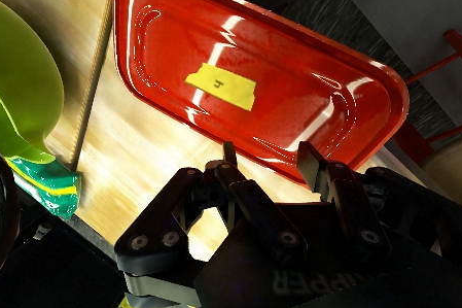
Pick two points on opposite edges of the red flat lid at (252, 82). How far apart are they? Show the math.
Real size ≈ 24.1 cm
Edges: (112, 16), (383, 144)
Size in pixels = √((383 - 112)² + (144 - 16)²) = 300 px
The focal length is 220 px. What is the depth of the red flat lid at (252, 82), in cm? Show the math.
Distance from the camera = focal length · real size / size in pixels = 220 · 24.1 / 300 = 17.7 cm
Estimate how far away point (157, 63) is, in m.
0.197
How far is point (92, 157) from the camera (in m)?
0.367
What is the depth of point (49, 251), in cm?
109.5
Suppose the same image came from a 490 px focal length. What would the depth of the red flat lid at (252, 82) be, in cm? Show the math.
Distance from the camera = focal length · real size / size in pixels = 490 · 24.1 / 300 = 39.4 cm
